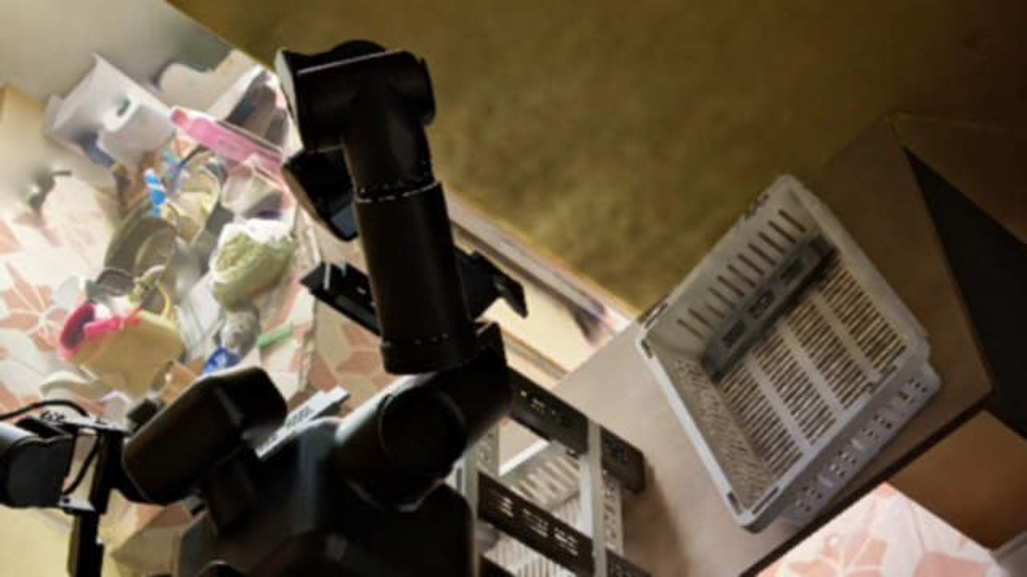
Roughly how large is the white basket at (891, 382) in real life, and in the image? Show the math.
Real span ≈ 29.1 cm
Edge pixels: (694, 448), (875, 267)
Span in pixels = √((875 − 694)² + (448 − 267)²) = 256 px
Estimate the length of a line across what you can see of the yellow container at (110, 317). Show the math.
Real span ≈ 21.0 cm
Edge pixels: (105, 398), (114, 268)
Span in pixels = √((114 − 105)² + (398 − 268)²) = 130 px
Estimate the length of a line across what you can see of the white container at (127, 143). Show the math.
Real span ≈ 24.0 cm
Edge pixels: (70, 93), (177, 172)
Span in pixels = √((177 − 70)² + (172 − 93)²) = 133 px
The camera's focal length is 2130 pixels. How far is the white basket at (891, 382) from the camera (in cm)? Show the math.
Depth = focal length × real span / span in pixels = 2130 × 29.1 / 256 = 242.1 cm
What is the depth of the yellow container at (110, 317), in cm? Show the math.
Depth = focal length × real span / span in pixels = 2130 × 21.0 / 130 = 344.1 cm
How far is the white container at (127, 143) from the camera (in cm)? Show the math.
Depth = focal length × real span / span in pixels = 2130 × 24.0 / 133 = 384.4 cm
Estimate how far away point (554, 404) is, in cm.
256.4
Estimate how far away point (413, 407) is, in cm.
194.2
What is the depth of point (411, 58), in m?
1.957
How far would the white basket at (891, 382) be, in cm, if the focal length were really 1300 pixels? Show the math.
Depth = focal length × real span / span in pixels = 1300 × 29.1 / 256 = 147.8 cm
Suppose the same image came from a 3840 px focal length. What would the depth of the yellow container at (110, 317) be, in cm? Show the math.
Depth = focal length × real span / span in pixels = 3840 × 21.0 / 130 = 620.3 cm
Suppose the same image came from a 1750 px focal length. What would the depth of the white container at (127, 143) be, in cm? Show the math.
Depth = focal length × real span / span in pixels = 1750 × 24.0 / 133 = 315.8 cm
